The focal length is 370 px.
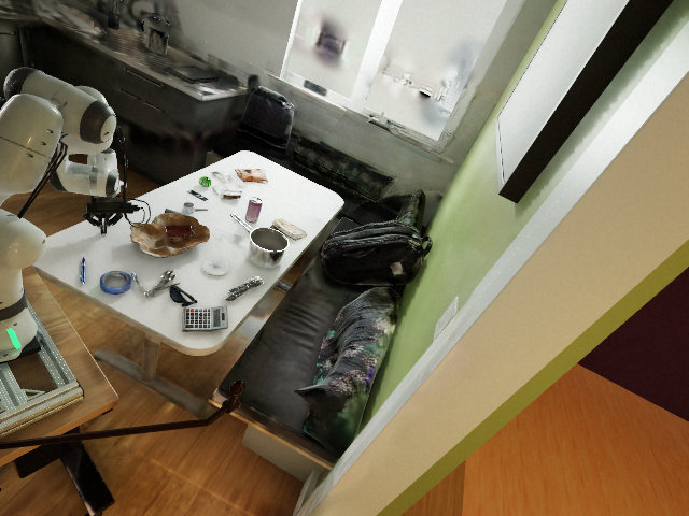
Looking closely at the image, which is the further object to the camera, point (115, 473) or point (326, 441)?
point (115, 473)

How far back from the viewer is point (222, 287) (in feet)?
4.703

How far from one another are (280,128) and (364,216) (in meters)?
0.919

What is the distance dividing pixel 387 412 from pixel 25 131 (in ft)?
3.269

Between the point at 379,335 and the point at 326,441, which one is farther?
the point at 379,335

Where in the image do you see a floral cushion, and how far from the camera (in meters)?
(373,321), 1.604 meters

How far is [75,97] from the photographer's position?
83.5 cm

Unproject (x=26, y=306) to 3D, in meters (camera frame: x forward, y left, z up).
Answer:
(0.922, 0.799, -0.123)

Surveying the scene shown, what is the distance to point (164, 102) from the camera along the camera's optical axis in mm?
2643

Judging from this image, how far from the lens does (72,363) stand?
996 millimetres

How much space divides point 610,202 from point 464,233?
895 millimetres

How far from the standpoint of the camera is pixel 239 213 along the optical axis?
6.139 ft

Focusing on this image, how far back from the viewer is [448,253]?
4.909 ft

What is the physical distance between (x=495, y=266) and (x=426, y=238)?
1361 millimetres

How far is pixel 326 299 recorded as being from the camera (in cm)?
192.1

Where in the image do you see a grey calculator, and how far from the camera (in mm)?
(201, 317), 1267 mm

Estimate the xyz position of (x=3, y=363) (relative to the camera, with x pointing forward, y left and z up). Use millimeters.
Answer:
(907, 842, -262)

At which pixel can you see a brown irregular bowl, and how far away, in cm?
(154,246), 144.7 cm

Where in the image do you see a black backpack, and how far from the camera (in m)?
(389, 258), 1.867 m

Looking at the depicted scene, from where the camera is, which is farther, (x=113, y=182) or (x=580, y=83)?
(x=113, y=182)

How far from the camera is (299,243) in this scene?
1.853 metres

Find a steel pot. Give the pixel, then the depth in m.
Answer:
(272, 246), 1.720 m
